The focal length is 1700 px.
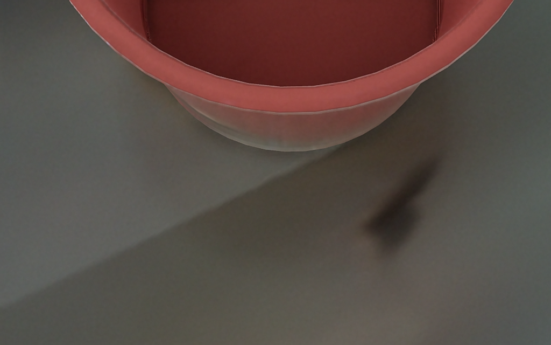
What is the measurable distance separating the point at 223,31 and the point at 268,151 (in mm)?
77

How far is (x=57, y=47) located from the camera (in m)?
1.03

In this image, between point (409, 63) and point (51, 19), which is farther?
point (51, 19)

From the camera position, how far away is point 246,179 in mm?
1009

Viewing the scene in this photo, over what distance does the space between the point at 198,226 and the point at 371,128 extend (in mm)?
117

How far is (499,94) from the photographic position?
3.337ft

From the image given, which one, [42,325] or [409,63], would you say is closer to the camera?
[409,63]

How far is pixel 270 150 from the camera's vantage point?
3.320 ft

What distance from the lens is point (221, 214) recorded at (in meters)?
1.00

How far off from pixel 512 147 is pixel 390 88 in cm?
26.9

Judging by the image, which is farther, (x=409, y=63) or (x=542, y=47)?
(x=542, y=47)

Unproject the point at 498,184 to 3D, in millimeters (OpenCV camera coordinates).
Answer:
(132, 7, 1006)

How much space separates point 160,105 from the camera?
3.340 feet

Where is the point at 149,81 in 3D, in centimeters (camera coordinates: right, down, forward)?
(-7.6, -5.4, 102.1)

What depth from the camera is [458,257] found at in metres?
1.00

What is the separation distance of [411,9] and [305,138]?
12.9 centimetres

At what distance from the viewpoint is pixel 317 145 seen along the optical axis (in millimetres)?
981

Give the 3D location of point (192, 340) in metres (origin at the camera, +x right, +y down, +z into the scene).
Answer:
(-0.048, 0.098, 0.990)

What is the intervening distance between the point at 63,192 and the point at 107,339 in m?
0.09

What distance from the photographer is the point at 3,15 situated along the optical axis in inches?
40.54

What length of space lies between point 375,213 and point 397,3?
12.7cm
